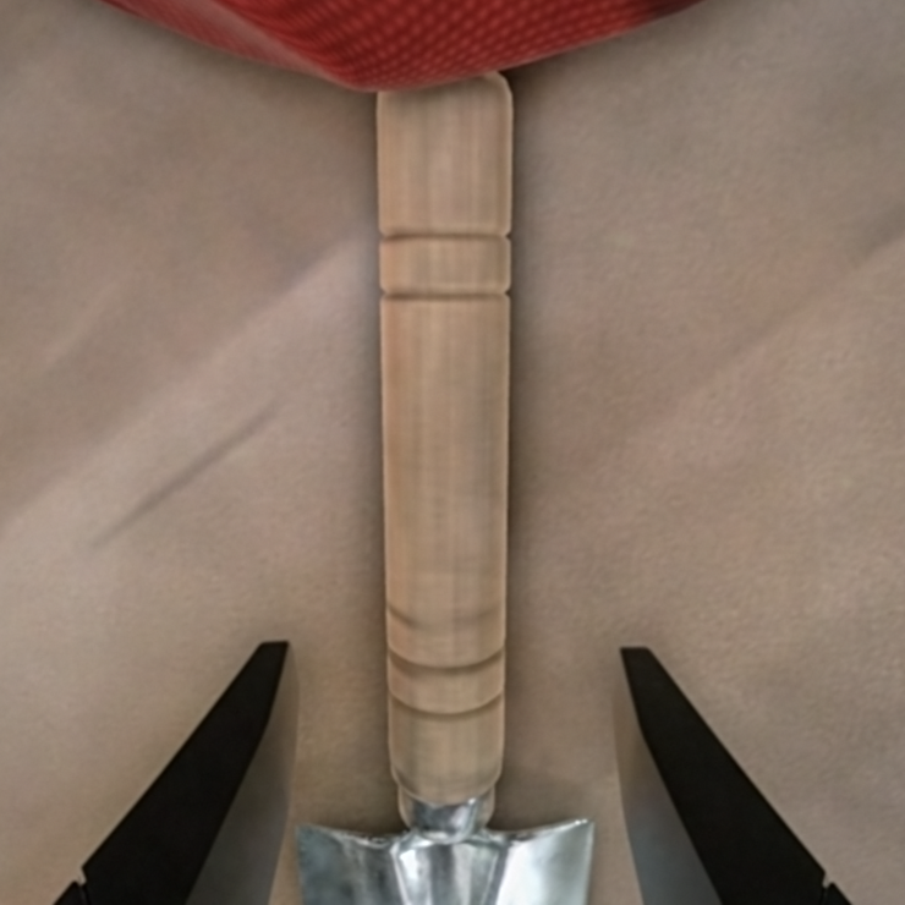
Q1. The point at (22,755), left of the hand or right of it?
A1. Left

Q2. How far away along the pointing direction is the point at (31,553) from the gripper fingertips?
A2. 2.0 centimetres

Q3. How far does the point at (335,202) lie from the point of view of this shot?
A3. 10.6 centimetres

